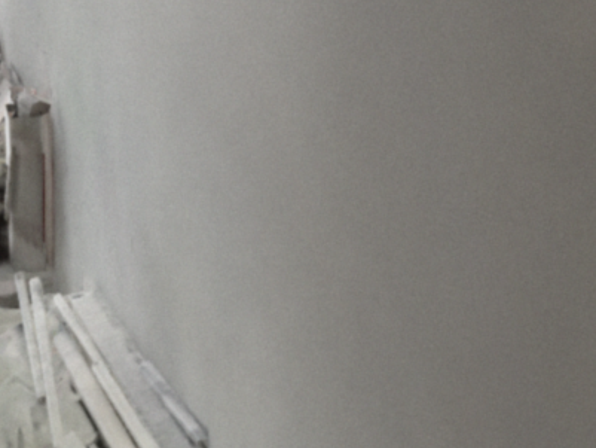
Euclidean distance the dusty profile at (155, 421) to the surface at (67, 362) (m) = 0.41
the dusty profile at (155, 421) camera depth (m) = 2.95
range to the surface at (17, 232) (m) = 3.87
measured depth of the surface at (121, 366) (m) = 3.16
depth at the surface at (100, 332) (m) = 3.31
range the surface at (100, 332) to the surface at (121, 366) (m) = 0.16
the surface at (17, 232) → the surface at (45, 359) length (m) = 0.56
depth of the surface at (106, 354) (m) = 3.22
